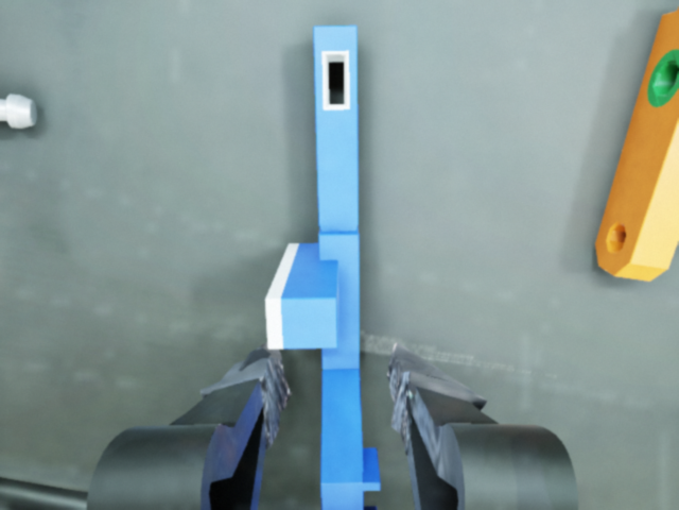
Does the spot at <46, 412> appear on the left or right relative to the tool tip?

My answer: left.

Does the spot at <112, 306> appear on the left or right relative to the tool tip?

My answer: left.

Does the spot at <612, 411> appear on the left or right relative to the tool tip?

My answer: right.

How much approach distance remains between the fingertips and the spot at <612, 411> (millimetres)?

18 millimetres more.

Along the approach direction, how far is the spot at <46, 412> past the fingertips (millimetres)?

18 millimetres ahead.

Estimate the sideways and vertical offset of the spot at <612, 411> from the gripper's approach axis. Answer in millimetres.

Shift 102 millimetres right and 28 millimetres down.

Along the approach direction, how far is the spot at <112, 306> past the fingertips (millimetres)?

19 millimetres ahead.

